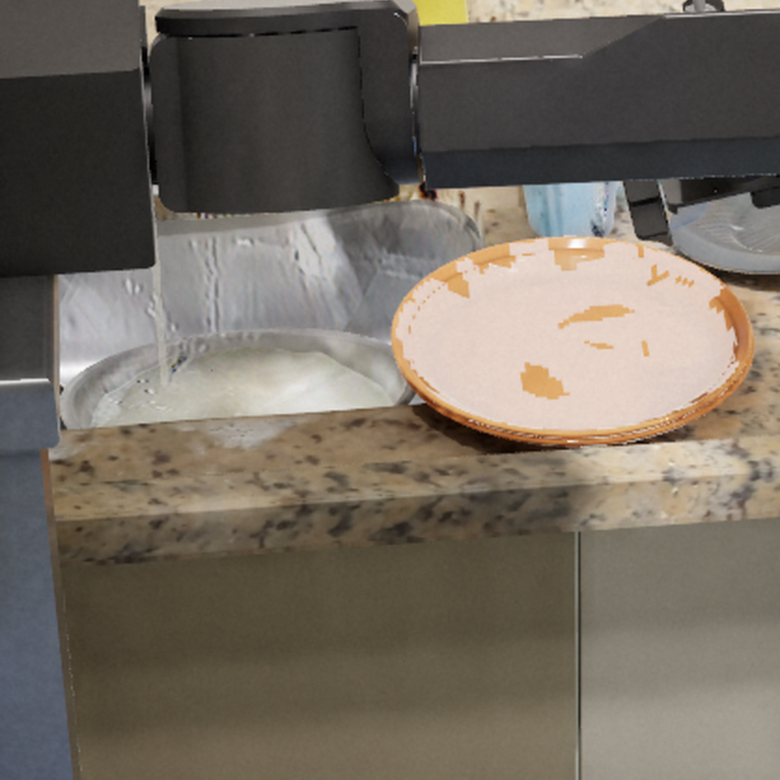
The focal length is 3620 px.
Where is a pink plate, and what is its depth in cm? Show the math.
Position in the image: (564, 327)
Opposite edges: (390, 337), (752, 337)
Size in the image = 752 - 390 = 362 px
True size ≈ 24.8 cm
Depth = focal length * true size / size in the image = 3620 * 24.8 / 362 = 248.0 cm
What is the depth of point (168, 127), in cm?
184.3
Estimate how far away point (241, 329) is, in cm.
277.2
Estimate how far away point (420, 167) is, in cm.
188.0
